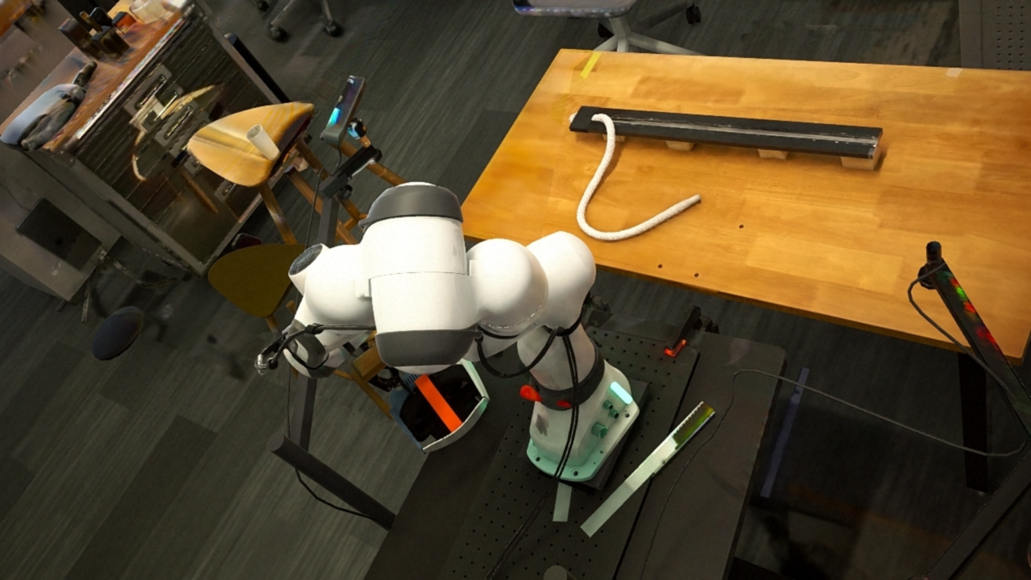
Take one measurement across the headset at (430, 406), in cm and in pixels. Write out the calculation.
Actual span ≈ 17.5 cm
Endpoints: (397, 423), (481, 381)
Apparent span = √((481 - 397)² + (423 - 381)²) = 94 px
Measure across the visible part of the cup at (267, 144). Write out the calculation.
Actual span ≈ 11.2 cm
Endpoints: (250, 128), (279, 156)
Apparent span = √((279 - 250)² + (156 - 128)²) = 40 px
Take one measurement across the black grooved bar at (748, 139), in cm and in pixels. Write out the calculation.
Actual span ≈ 67.2 cm
Endpoints: (569, 126), (880, 149)
Apparent span = √((880 - 569)² + (149 - 126)²) = 312 px
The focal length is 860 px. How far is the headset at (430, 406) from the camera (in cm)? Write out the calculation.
Distance = focal length × actual span / apparent span = 860 × 17.5 / 94 = 160.1 cm
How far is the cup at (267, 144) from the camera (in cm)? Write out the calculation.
Distance = focal length × actual span / apparent span = 860 × 11.2 / 40 = 240.8 cm
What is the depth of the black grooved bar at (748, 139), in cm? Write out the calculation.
Distance = focal length × actual span / apparent span = 860 × 67.2 / 312 = 185.2 cm
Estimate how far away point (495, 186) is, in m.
2.042
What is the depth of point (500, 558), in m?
1.435
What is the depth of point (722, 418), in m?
1.253
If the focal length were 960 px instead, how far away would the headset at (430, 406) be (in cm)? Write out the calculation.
Distance = focal length × actual span / apparent span = 960 × 17.5 / 94 = 178.7 cm
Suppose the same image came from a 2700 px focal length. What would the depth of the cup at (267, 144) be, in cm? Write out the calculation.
Distance = focal length × actual span / apparent span = 2700 × 11.2 / 40 = 756.0 cm
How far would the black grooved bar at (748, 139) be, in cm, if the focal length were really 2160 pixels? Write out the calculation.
Distance = focal length × actual span / apparent span = 2160 × 67.2 / 312 = 465.2 cm
